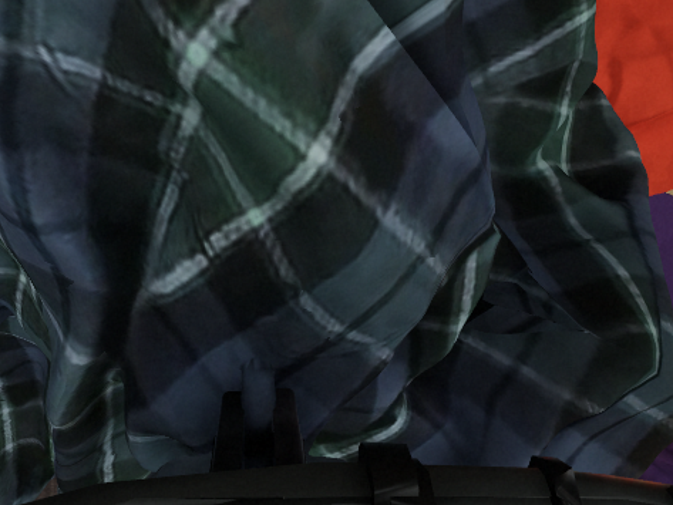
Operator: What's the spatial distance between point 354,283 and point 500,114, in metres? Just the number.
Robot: 0.129
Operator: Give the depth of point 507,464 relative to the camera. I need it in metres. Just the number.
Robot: 0.173
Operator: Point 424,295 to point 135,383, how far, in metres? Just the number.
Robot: 0.082
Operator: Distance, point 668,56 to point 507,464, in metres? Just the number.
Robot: 0.390
